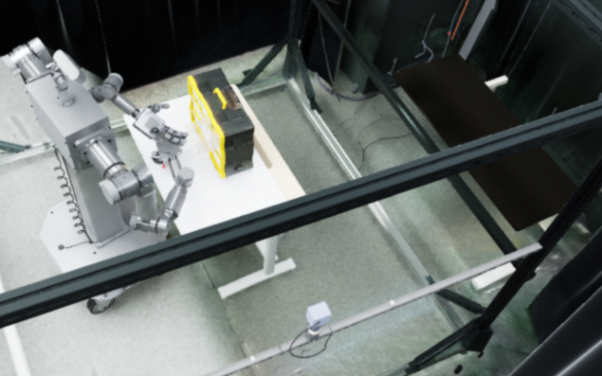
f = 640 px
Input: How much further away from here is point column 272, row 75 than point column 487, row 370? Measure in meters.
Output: 1.09
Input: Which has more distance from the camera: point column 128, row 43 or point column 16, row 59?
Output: point column 128, row 43
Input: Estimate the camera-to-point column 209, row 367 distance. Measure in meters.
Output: 3.20
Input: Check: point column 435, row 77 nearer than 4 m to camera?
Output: Yes
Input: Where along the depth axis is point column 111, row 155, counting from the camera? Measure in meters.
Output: 2.32
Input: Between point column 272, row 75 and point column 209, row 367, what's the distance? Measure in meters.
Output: 2.08
